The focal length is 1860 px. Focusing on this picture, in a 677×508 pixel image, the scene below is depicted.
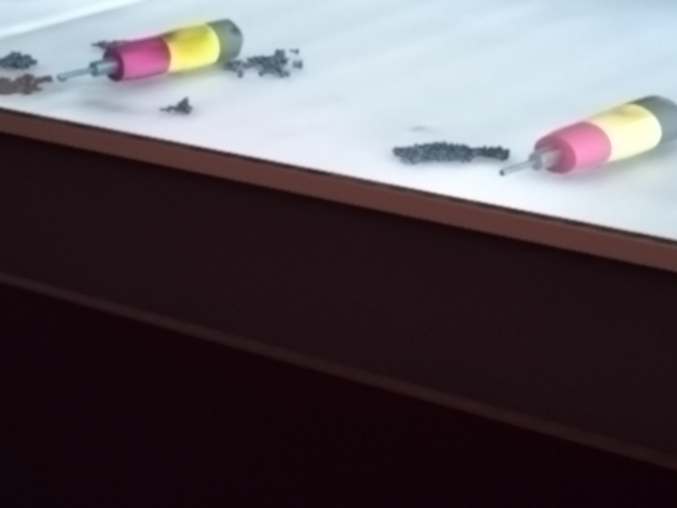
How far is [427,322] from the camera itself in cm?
141.0

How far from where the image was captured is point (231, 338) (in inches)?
60.45

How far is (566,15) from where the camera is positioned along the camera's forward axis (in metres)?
1.900

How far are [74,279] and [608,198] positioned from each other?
0.539m

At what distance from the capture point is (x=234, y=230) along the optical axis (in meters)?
1.508

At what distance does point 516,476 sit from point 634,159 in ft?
0.836

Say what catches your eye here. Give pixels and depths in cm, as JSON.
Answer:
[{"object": "screwdriver", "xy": [660, 126], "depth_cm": 140.4}]

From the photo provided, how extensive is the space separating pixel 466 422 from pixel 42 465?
1.630 feet

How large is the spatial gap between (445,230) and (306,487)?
0.270 meters

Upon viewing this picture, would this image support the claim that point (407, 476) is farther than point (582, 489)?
Yes

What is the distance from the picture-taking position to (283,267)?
148.6cm

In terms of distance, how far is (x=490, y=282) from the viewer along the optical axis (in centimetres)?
136.3

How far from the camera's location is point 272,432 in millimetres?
1522

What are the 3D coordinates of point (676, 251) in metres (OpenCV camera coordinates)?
(0.223, -0.001, 1.233)

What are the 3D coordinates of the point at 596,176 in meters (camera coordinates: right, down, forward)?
(0.190, -0.057, 1.368)

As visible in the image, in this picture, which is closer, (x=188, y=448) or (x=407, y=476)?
(x=407, y=476)

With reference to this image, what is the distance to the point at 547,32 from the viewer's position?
182.6 cm

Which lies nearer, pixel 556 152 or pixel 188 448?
pixel 556 152
